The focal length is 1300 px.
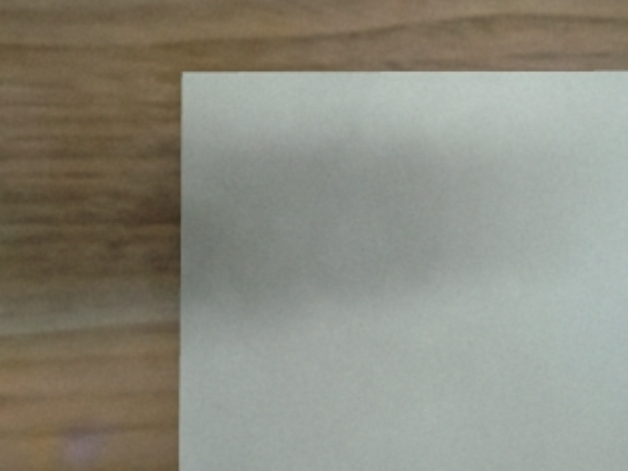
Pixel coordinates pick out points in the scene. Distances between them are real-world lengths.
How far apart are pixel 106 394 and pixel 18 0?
7.9cm

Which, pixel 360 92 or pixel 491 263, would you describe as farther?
pixel 491 263

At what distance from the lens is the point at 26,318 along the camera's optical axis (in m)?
0.250

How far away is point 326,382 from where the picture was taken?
0.278 metres

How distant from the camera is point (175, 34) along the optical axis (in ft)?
0.833

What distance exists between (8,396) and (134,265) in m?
0.035

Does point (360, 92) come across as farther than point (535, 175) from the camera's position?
No

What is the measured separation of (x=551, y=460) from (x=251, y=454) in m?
0.076

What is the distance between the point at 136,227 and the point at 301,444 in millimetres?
60

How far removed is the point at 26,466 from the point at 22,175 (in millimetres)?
57

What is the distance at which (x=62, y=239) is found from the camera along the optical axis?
0.822 ft

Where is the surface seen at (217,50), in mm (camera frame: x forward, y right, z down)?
(258, -19, -37)

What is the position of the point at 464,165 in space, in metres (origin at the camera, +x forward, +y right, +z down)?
(0.284, 0.033, -0.015)

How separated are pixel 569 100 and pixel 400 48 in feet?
0.143

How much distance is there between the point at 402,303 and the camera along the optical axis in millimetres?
283

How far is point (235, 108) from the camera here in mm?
259

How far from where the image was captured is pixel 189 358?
0.864 ft

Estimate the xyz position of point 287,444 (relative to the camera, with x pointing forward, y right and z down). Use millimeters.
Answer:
(276, -6, 44)

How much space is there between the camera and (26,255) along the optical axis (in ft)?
0.814

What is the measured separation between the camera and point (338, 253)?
0.274 meters
